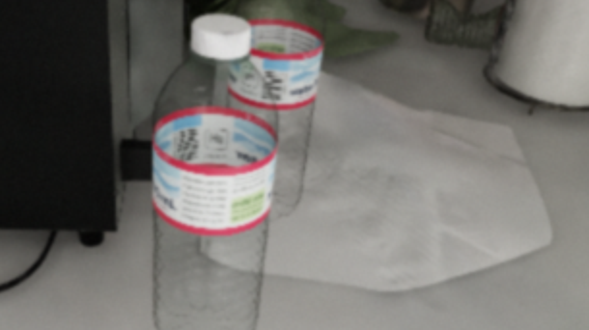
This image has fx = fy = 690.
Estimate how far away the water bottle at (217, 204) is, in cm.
35.4
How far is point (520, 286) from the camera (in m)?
0.49
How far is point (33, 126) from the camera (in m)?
0.41
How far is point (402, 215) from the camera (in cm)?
53.3
